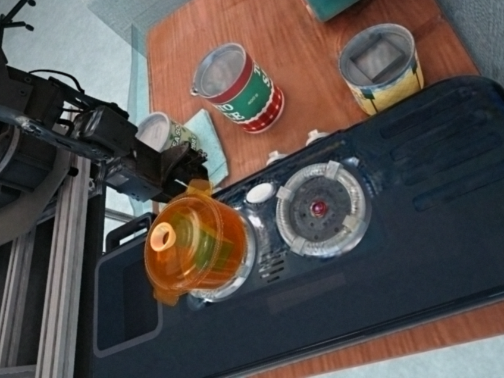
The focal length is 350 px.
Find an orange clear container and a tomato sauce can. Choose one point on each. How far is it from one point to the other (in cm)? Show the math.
Orange clear container: at (229, 250), depth ≈ 29.5 cm
Tomato sauce can: at (249, 96), depth ≈ 36.8 cm
Gap in the image plane ≈ 15.0 cm
Depth gap = 36.8 - 29.5 = 7.3 cm
Total distance = √(gap in the image plane² + depth gap²) = √(15.0² + 7.3²) = 16.7 cm
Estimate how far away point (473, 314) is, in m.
0.264
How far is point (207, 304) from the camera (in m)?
0.331
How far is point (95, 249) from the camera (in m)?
0.489
